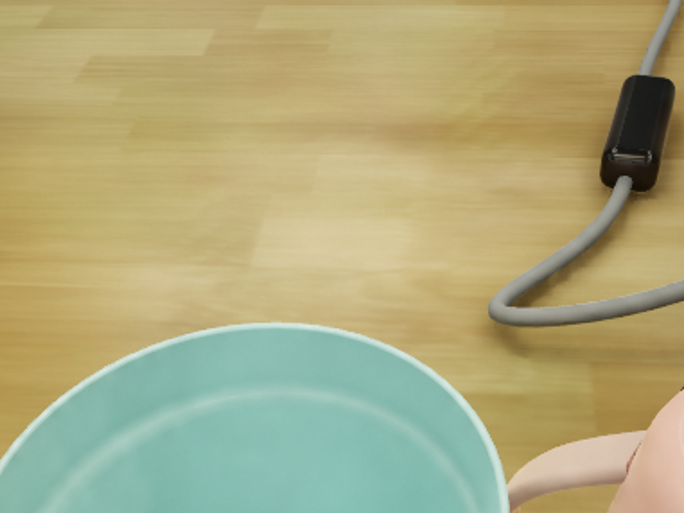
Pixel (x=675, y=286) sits 24.6 cm from the camera.
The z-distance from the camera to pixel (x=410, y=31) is 43.7 cm.
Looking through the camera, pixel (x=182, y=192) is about 34.5 cm away.
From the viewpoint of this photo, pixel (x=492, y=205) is 32.6 cm away.
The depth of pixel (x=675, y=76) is 38.9 cm.
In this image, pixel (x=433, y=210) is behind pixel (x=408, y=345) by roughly 5.2 cm.
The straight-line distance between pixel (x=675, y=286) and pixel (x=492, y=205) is 9.2 cm.
